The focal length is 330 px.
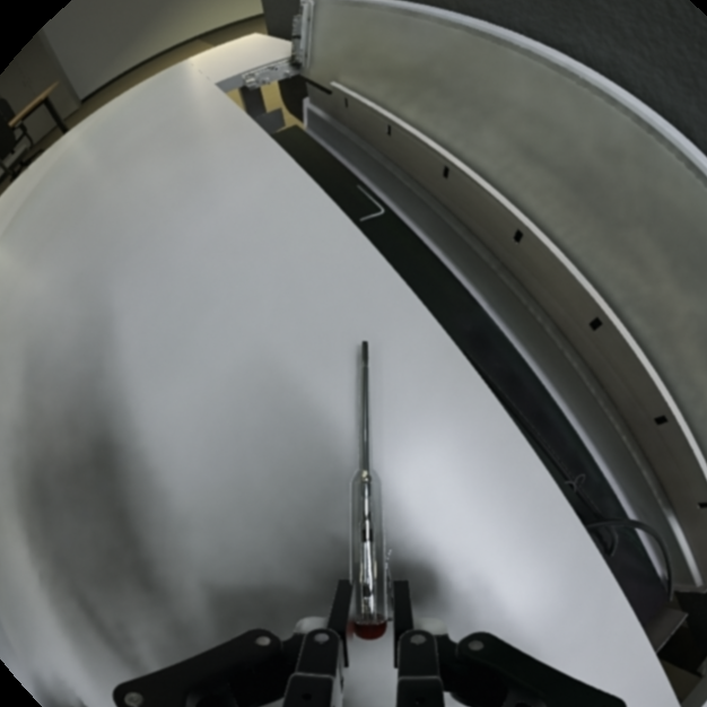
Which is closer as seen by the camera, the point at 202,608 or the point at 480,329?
the point at 202,608

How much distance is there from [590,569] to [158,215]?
0.39 meters

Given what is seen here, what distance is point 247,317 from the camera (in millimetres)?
186

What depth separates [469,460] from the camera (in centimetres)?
14.7

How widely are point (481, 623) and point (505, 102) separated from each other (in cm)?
34.9

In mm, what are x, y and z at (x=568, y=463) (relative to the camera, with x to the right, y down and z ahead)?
(199, 102, 249)

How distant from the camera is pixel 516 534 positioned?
0.13 meters

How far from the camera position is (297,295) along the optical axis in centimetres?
18.9

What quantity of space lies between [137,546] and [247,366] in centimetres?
12.8

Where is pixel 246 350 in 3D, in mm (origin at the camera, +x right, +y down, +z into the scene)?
(-60, -2, 178)

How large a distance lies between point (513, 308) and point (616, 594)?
263 mm

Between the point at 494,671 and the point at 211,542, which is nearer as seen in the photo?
the point at 494,671

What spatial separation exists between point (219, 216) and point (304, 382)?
0.497 feet

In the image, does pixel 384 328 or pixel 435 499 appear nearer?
pixel 435 499

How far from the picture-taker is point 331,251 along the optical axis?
199mm

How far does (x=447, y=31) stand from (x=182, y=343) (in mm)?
333

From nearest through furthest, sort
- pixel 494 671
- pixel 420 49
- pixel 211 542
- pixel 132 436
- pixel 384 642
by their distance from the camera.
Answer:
1. pixel 494 671
2. pixel 384 642
3. pixel 211 542
4. pixel 132 436
5. pixel 420 49

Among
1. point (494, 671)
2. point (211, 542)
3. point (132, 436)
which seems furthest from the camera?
point (132, 436)

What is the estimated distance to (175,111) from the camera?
33.0 cm

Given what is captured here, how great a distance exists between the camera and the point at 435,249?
0.36 m

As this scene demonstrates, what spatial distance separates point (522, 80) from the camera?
0.17 m

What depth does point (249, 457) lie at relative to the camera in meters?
0.16

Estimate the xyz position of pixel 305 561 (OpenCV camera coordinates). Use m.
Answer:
(-0.025, 0.099, 0.135)
